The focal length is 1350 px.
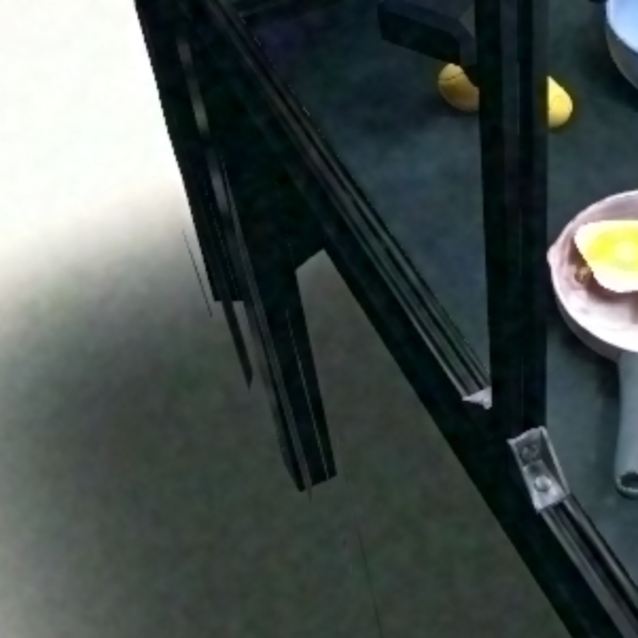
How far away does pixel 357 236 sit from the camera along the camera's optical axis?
78.1cm

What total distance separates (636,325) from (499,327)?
162 mm

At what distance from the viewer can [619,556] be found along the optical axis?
64.8 centimetres

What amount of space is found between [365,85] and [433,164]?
9.1 centimetres

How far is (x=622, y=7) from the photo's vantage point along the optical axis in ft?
2.826

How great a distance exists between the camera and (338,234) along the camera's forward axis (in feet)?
2.663

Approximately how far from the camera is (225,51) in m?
0.926

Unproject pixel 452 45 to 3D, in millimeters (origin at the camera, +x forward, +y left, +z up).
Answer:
(712, -71, 146)

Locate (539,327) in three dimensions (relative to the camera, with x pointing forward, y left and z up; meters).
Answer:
(0.589, -0.097, -0.004)

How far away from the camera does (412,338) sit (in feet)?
2.455

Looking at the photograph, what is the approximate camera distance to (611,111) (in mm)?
851

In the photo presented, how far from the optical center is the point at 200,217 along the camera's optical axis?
1.249 metres

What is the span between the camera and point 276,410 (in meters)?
1.494

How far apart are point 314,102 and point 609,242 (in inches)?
9.56

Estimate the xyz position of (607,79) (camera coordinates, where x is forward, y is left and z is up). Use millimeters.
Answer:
(871, -190, 158)
